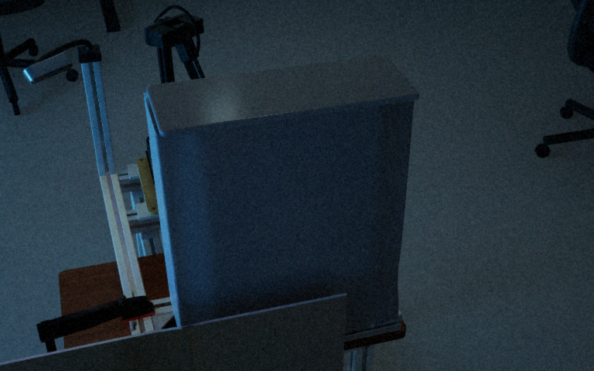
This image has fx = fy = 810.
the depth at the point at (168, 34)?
Approximately 4.8 feet

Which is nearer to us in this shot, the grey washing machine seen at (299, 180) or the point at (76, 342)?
The grey washing machine seen at (299, 180)

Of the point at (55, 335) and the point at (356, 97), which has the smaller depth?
The point at (356, 97)

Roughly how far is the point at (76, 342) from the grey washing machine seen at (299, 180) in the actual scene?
Approximately 1.8 feet

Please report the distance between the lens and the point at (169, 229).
Approximately 3.9 feet

